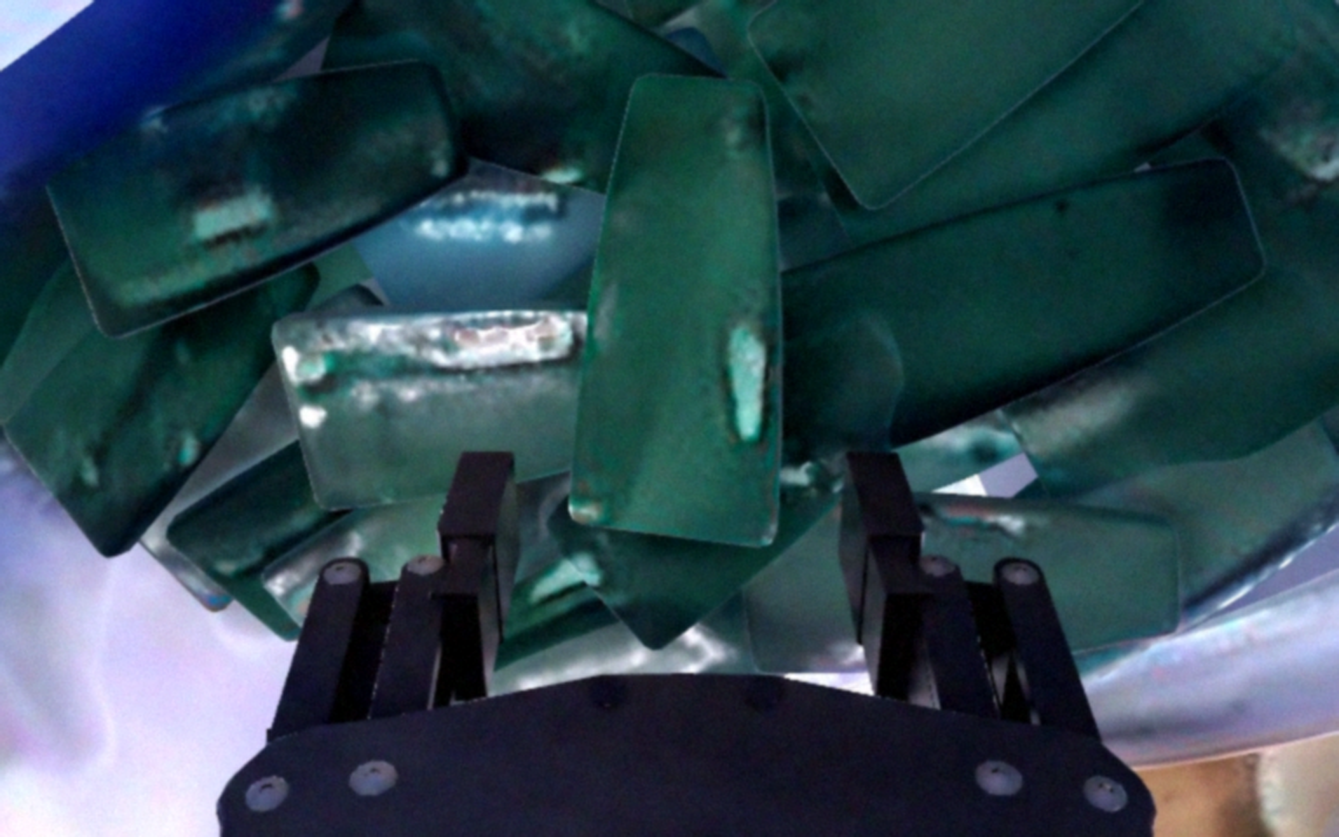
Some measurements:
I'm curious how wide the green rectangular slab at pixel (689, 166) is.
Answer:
33 millimetres
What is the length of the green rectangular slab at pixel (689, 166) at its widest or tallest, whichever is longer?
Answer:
78 millimetres
